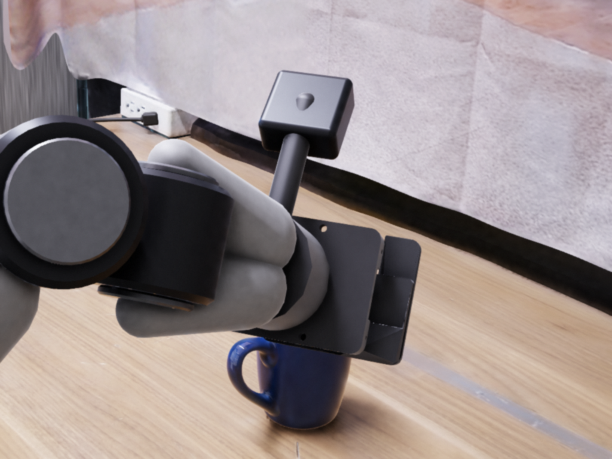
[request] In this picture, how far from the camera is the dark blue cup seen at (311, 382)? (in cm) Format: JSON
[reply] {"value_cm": 85.0}
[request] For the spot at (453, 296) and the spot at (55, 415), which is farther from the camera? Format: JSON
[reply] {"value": "spot at (453, 296)"}
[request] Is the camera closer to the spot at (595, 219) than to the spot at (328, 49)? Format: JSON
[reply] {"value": true}
